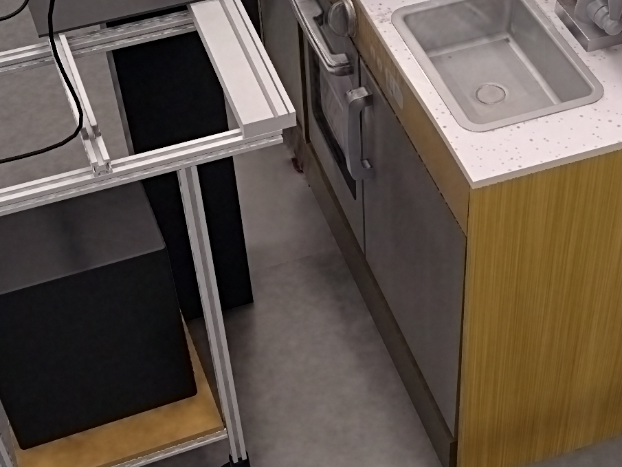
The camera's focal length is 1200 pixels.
From the viewpoint of this photo, the tap lever at (616,2) is 140 centimeters away.
Of the point at (264,84) and the point at (584,335), the camera is closer to the point at (264,84).
The z-distance from the camera to the point at (1,391) is 154 centimeters.
From where the picture was taken, the point at (6,22) is about 264 centimeters away.
Looking through the camera, the point at (449,313) is about 155 centimeters away.
